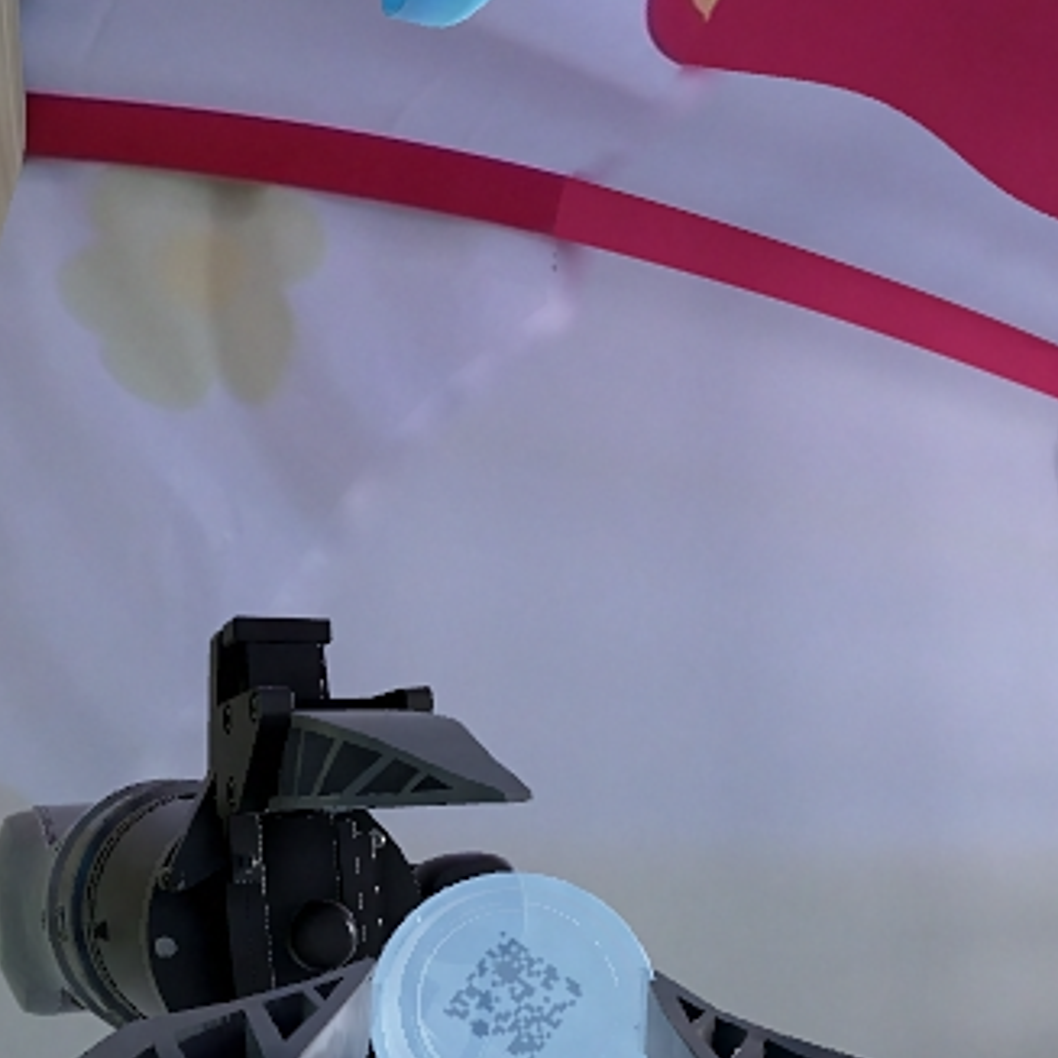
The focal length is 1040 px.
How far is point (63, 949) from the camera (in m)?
0.269
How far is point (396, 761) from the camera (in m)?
0.163
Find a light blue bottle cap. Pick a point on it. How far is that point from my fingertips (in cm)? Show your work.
Where the fingertips would meet: at (509, 1028), depth ~ 11.9 cm
Light blue bottle cap: at (496, 1014), depth ~ 12.1 cm
Ahead = object depth - fingertip depth = 12.1 - 11.9 = 0.2 cm
Right of the fingertips ~ -0.2 cm
Down from the fingertips ~ -0.1 cm
Straight-line distance = sqrt(ahead**2 + right**2 + down**2) = sqrt(0.2**2 + (-0.2)**2 + (-0.1)**2) = 0.3 cm
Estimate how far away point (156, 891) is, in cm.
20.6
